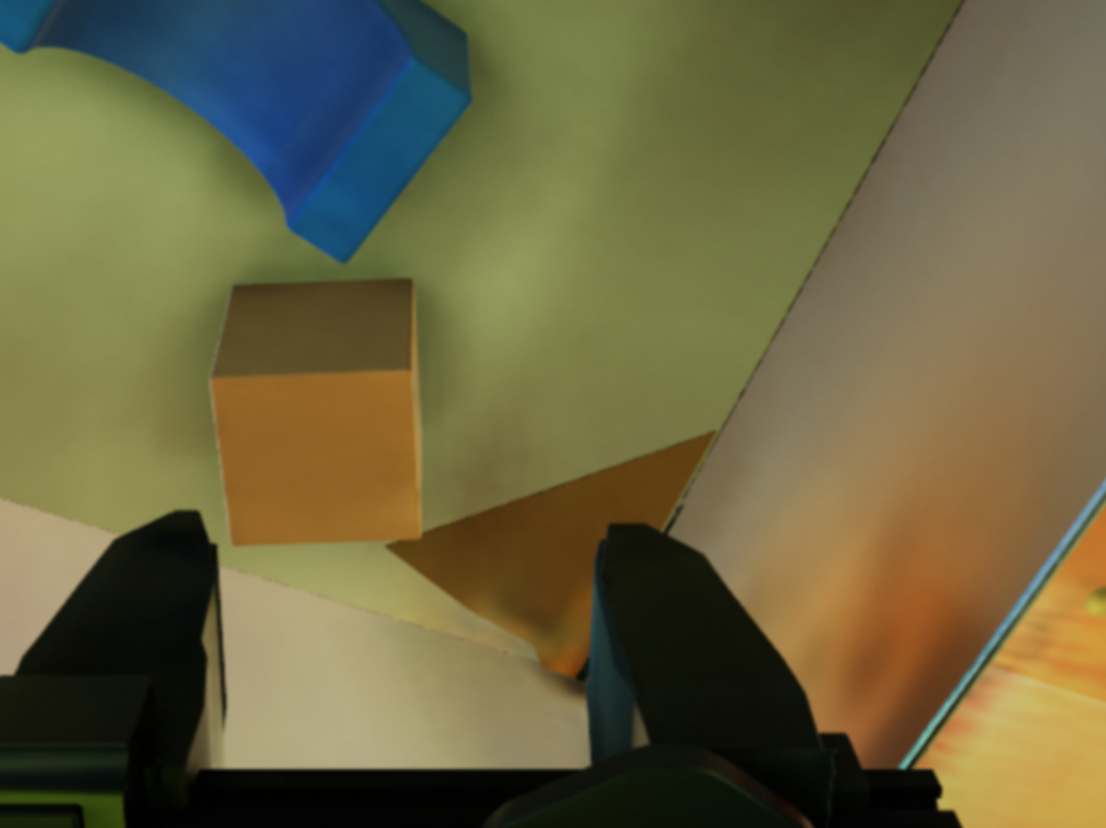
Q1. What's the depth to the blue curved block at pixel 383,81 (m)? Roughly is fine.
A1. Approximately 0.21 m.

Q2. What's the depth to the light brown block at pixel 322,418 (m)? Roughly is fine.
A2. Approximately 0.23 m.

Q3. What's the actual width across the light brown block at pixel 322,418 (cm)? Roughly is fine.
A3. 3 cm or so.

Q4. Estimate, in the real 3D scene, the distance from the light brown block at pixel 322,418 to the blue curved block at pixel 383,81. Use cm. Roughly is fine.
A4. About 5 cm apart.

